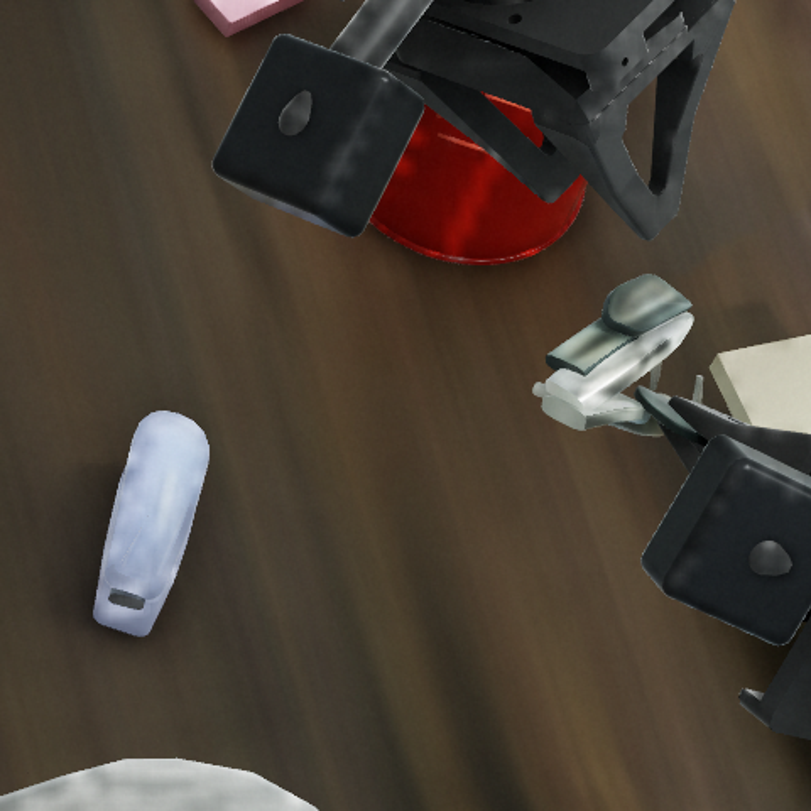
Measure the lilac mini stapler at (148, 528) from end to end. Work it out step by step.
Real size ≈ 7.6 cm
Edges: (121, 631), (179, 414)
Size in the image = √((179 - 121)² + (631 - 414)²) = 225 px
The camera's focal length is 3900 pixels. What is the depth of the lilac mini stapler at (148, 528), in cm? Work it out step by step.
Depth = focal length · real size / size in the image = 3900 · 7.6 / 225 = 131.7 cm
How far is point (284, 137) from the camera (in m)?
1.01
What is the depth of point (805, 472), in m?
1.08
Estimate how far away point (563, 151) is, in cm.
106.7
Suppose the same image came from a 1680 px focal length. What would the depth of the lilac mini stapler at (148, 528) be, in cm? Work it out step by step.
Depth = focal length · real size / size in the image = 1680 · 7.6 / 225 = 56.7 cm
